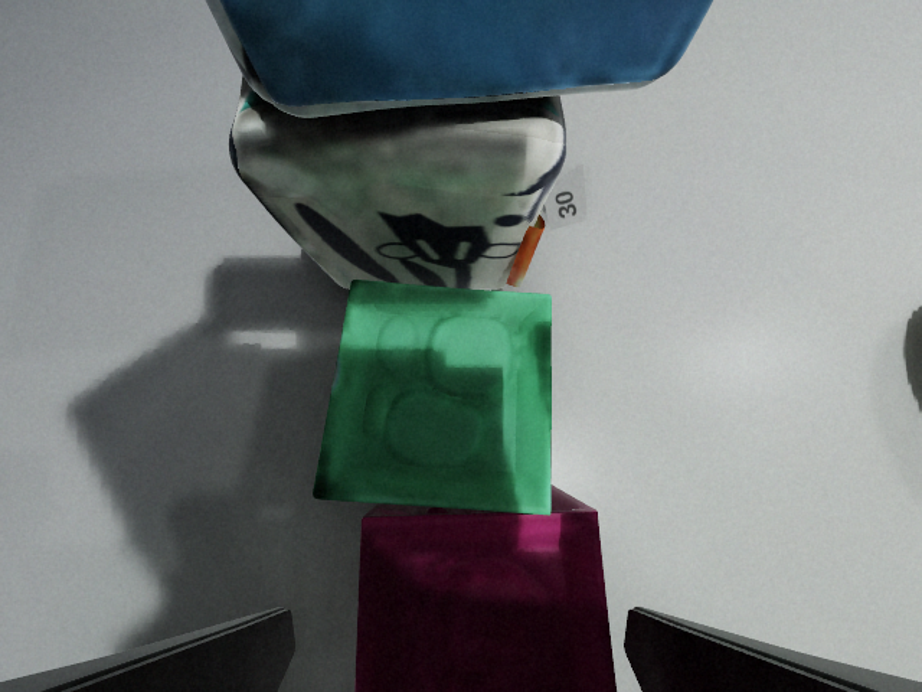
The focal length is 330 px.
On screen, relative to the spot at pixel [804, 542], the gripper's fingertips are lower.
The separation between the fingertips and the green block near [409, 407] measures 0.050 m.
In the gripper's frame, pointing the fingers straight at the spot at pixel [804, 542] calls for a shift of 0.126 m right and 0.018 m down.
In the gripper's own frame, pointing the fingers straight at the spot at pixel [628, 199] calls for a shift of 0.080 m right and 0.113 m up.
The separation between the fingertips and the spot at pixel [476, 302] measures 0.076 m.
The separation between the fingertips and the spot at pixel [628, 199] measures 0.175 m.
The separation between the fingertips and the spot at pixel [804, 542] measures 0.135 m.
